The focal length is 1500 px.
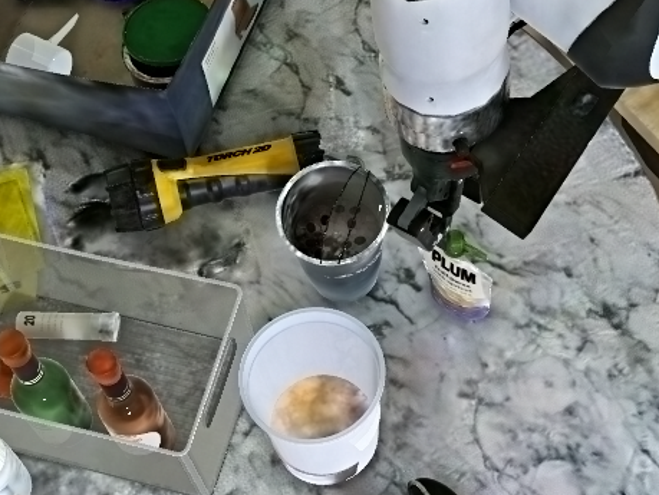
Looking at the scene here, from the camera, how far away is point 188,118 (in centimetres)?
140.6

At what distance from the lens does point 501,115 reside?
3.388 feet

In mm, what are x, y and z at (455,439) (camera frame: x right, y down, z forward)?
(109, 166, 1300)

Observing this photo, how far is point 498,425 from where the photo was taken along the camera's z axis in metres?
1.302

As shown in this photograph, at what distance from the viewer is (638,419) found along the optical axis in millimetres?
1292

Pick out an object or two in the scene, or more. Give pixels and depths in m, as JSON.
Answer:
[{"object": "fruit puree squeeze pouch", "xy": [452, 277], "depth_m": 1.286}, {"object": "grey tumbler", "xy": [362, 233], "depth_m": 1.259}]

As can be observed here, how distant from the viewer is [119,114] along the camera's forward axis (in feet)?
4.599

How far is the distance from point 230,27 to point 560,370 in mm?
454

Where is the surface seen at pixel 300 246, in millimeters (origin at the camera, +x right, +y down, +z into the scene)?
(-25, -1, 1304)

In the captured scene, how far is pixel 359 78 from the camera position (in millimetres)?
1475

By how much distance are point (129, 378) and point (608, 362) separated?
416 millimetres

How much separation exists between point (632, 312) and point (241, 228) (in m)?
0.367

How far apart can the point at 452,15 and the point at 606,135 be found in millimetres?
551

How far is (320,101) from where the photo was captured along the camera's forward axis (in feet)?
4.814

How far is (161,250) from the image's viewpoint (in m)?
1.410
